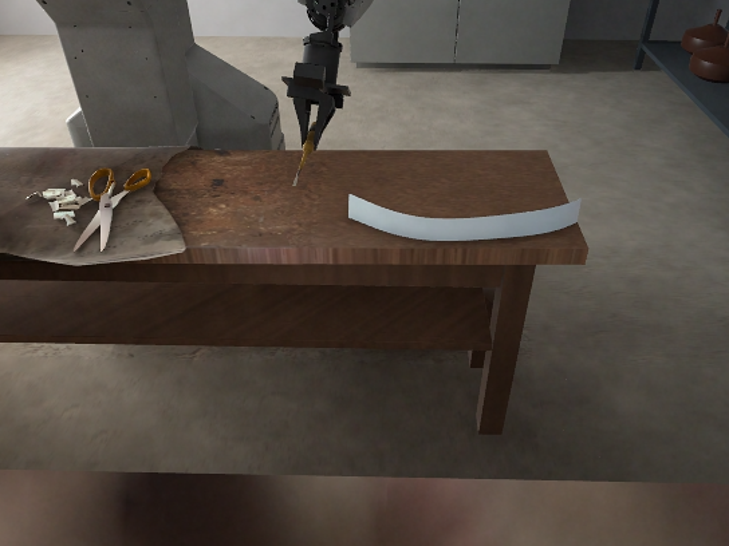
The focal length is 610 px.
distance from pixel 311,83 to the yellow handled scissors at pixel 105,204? About 0.37 m, straight-line.
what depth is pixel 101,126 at I'd say 1.26 m.
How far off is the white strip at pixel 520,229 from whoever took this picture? Somewhere near 0.87 m.
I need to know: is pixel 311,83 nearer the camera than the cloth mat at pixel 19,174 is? yes
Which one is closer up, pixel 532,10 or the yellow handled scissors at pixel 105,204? The yellow handled scissors at pixel 105,204, I think.
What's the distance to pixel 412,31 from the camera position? Around 2.53 m.
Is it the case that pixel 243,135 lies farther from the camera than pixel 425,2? no
